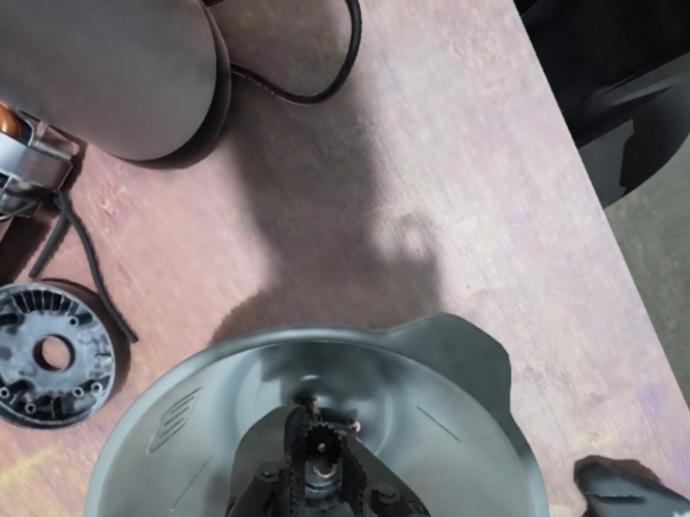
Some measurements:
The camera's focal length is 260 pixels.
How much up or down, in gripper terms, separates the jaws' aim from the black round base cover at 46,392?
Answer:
0.4cm up
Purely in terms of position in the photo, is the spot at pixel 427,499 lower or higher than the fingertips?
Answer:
lower
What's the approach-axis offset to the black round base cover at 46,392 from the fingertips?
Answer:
roughly 5.5cm
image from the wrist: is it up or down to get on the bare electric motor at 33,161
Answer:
up
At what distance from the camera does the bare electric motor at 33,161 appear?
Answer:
roughly 14.7cm
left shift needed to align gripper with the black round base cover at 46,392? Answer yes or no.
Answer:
yes
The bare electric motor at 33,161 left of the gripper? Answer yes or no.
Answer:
yes
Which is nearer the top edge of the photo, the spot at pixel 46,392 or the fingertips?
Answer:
the spot at pixel 46,392
